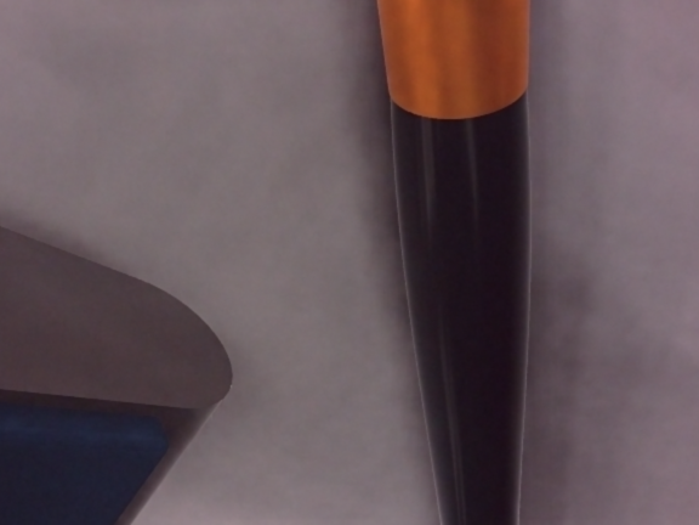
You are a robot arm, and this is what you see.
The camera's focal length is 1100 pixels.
The surface at column 353, row 46 — depth, in millimetres?
Answer: 101
I want to know how far the makeup brush @ column 464, row 362 is from the camera. Measure in millimetres.
Answer: 109
Looking at this photo, what's the depth of the surface at column 226, row 45, in millimetres?
Answer: 100
Give me the range from the camera to the surface at column 279, row 49. Measure in millimetres.
Answer: 101
Answer this for the image: the surface at column 652, row 50 closer to the camera than the surface at column 171, row 462?
Answer: No
What is the Euclidean distance between the surface at column 171, row 462 and the makeup brush @ column 464, row 362, in millimetres?
Answer: 39
